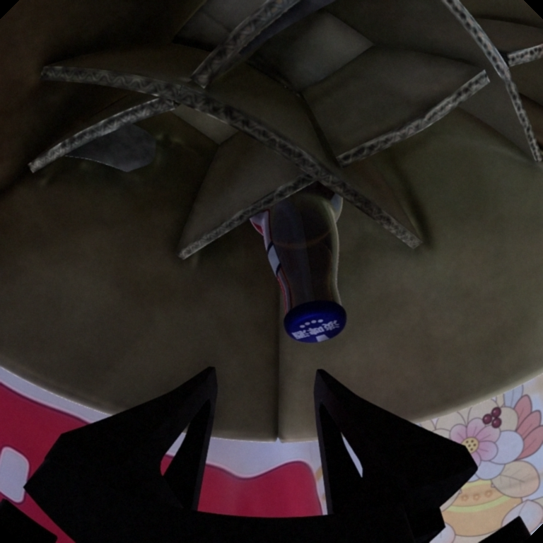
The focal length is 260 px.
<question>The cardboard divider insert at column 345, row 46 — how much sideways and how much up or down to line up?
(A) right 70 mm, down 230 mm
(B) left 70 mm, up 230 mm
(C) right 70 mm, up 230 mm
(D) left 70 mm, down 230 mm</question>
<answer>C</answer>
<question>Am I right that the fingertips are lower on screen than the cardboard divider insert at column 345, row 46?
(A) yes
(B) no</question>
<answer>A</answer>
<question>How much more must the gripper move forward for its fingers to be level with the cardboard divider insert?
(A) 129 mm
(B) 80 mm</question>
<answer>A</answer>
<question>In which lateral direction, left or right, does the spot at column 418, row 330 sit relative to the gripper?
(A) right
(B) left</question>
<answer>A</answer>
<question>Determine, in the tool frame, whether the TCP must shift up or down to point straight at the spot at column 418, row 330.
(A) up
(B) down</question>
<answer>A</answer>
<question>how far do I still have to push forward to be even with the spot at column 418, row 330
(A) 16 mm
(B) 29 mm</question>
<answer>A</answer>
